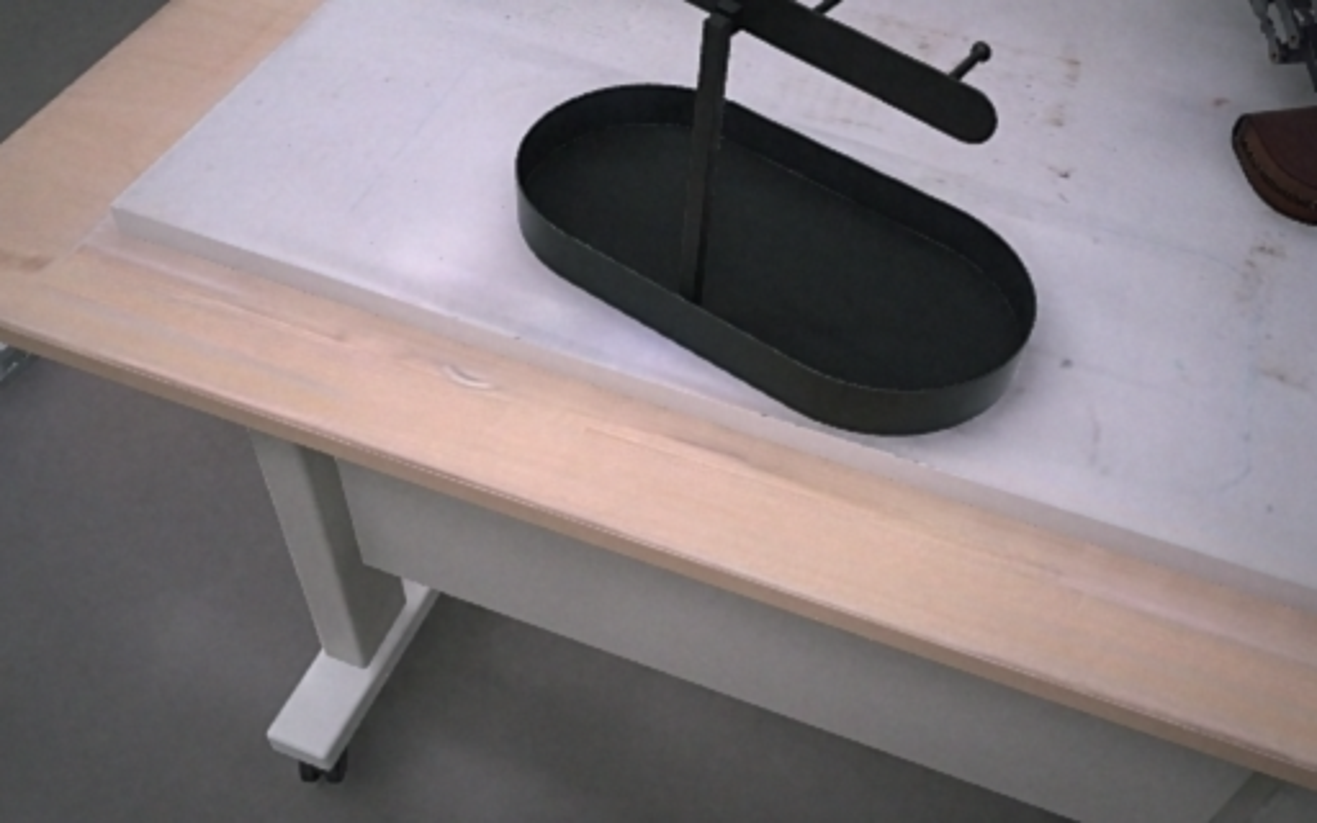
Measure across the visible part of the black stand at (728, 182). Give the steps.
Actual size ≈ 28.5 cm
Edge pixels: (532, 125), (1026, 269)
Size in the image = √((1026 − 532)² + (269 − 125)²) = 515 px
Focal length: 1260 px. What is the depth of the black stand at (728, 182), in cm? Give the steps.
Depth = focal length × actual size / size in the image = 1260 × 28.5 / 515 = 69.7 cm
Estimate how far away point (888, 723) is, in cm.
92.3
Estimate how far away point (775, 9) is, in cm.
50.6
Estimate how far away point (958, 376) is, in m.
0.632
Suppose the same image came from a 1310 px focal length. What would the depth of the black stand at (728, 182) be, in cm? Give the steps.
Depth = focal length × actual size / size in the image = 1310 × 28.5 / 515 = 72.5 cm
